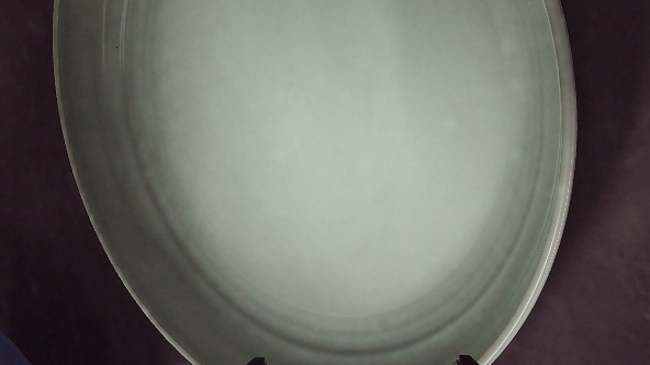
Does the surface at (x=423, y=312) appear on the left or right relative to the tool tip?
Right.

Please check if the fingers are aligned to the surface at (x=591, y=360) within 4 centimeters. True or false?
False.

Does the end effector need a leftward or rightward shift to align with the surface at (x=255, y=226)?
Left.

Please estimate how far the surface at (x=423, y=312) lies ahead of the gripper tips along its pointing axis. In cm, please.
8.6 centimeters.

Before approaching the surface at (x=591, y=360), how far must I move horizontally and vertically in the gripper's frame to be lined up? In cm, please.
Right: 6.1 centimeters and down: 3.3 centimeters.

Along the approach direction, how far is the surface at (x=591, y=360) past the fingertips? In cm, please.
6.3 centimeters.

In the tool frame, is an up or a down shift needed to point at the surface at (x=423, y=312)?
Down.

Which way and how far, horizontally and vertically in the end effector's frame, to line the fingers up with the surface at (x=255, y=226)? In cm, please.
Left: 3.7 centimeters and down: 2.2 centimeters.

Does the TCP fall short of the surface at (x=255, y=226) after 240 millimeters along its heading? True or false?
False.

